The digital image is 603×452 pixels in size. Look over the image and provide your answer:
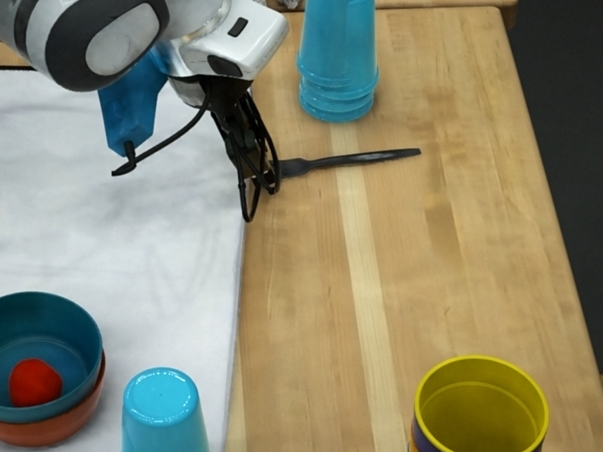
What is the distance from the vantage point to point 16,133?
1.466 meters

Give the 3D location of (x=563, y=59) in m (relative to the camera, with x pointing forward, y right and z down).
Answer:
(3.102, 0.547, -0.348)

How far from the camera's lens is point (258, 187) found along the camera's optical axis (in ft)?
4.198

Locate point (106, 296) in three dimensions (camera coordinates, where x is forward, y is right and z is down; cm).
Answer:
(132.4, -17.4, 6.3)

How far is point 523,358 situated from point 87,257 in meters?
0.404

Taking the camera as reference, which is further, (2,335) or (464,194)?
(464,194)

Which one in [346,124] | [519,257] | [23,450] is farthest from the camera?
[346,124]

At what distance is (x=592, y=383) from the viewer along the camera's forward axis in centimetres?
127.4

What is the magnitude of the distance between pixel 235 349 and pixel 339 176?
0.785 feet

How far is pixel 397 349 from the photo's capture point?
4.246ft

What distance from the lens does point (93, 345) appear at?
48.21 inches

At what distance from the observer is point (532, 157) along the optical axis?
1.466 m

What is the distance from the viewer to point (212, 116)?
4.422ft

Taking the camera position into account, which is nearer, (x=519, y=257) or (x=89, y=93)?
(x=519, y=257)

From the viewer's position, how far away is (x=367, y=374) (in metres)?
1.274

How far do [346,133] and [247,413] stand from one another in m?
0.358

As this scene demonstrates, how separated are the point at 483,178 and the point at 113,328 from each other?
1.300 feet
